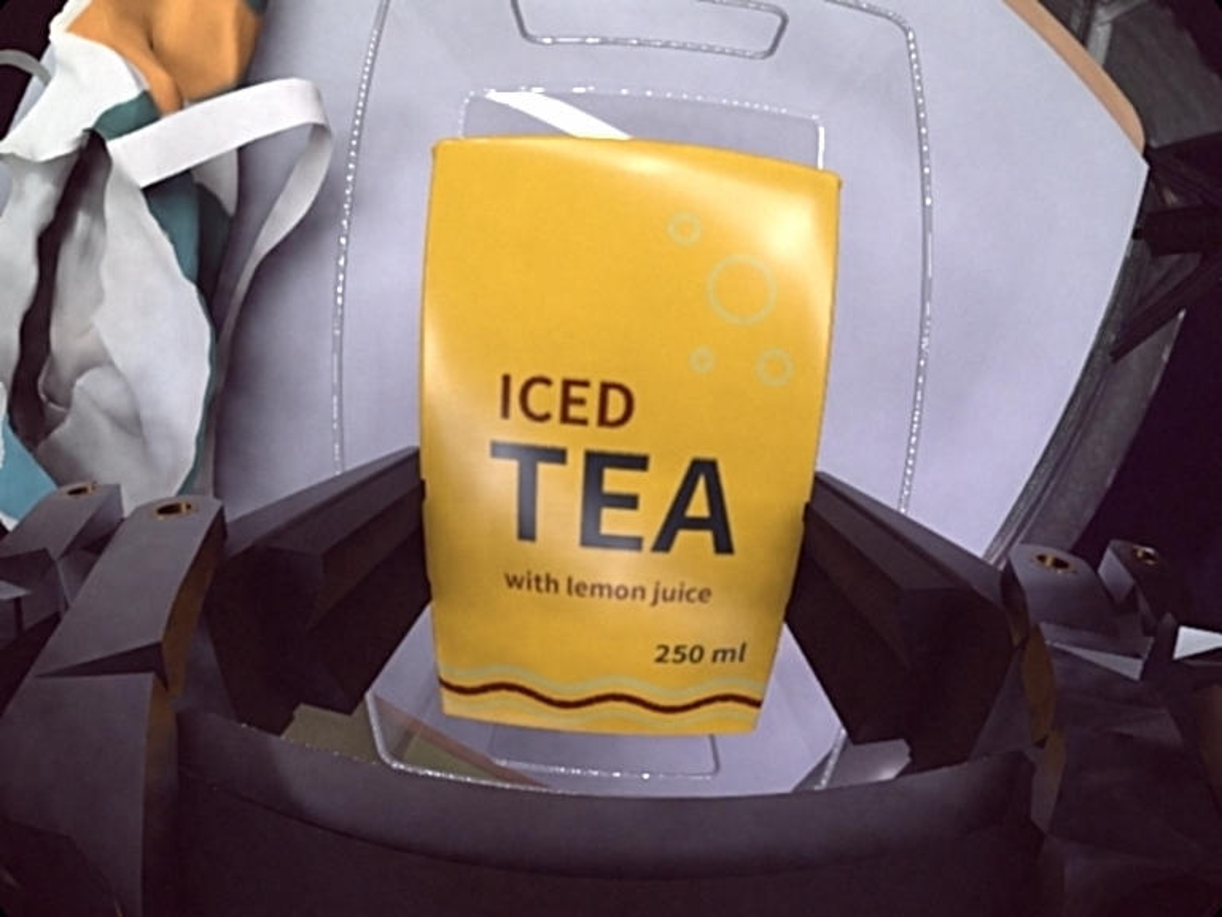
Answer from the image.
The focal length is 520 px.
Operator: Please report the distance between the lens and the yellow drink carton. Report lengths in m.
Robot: Around 0.072 metres.
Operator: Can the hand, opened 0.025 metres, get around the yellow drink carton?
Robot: No.
